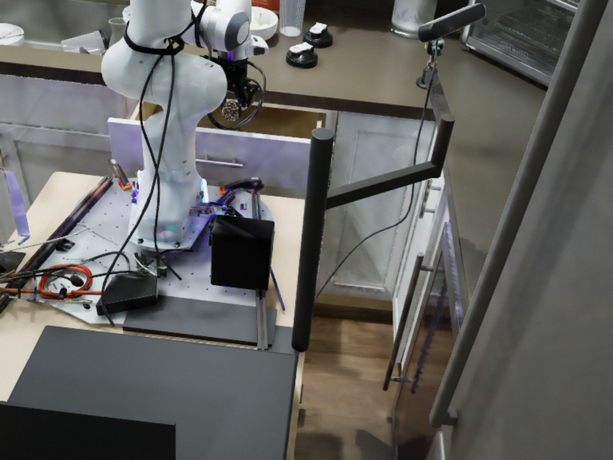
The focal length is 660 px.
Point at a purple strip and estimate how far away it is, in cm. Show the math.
Position in the image: (20, 209)
Opposite edges: (8, 170), (24, 241)
Apparent size = sqrt((24 - 8)^2 + (241 - 170)^2) = 73 px
True size: about 15.2 cm
Distance = focal length * true size / apparent size = 660 * 15.2 / 73 = 137.4 cm
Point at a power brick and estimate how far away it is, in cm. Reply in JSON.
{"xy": [118, 291], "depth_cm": 132.4}
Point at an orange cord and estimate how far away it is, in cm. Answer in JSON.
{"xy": [77, 268], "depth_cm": 139.1}
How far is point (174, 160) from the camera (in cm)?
139.3
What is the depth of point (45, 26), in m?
2.28
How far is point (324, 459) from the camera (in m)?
2.04
